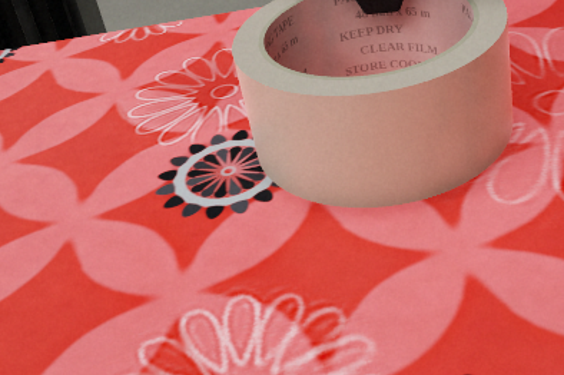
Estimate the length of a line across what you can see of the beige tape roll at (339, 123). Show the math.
Real span ≈ 9.3 cm
Edge pixels: (245, 105), (510, 75)
Span in the image = sqrt((510 - 245)^2 + (105 - 75)^2) = 267 px
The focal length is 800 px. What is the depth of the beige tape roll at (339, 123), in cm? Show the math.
Depth = focal length * real span / span in the image = 800 * 9.3 / 267 = 27.9 cm
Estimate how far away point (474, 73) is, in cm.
26.1
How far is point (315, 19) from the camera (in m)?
0.327
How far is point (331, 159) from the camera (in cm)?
26.6
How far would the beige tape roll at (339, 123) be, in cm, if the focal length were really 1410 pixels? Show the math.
Depth = focal length * real span / span in the image = 1410 * 9.3 / 267 = 49.1 cm
